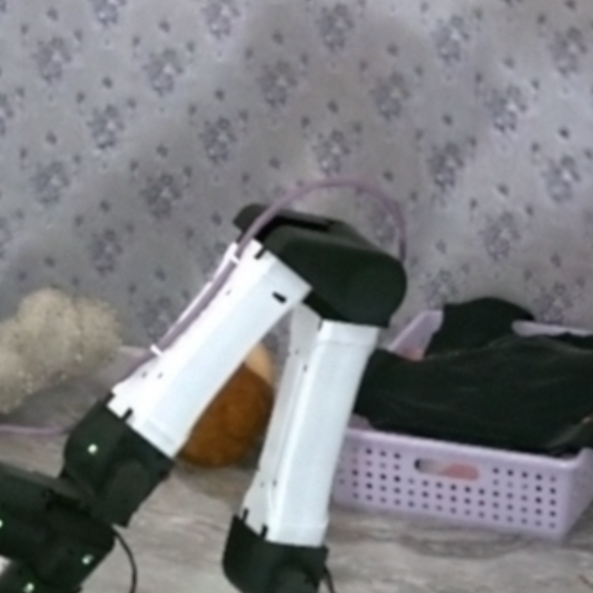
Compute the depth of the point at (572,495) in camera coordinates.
4.47 meters
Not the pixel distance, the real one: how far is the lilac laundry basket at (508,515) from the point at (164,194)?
0.59 meters
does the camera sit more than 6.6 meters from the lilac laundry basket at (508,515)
no
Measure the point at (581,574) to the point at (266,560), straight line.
0.48 meters
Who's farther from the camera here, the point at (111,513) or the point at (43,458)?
the point at (43,458)
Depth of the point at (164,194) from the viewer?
4.87 meters
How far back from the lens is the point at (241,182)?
4.84 meters
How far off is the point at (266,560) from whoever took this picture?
4.03 meters
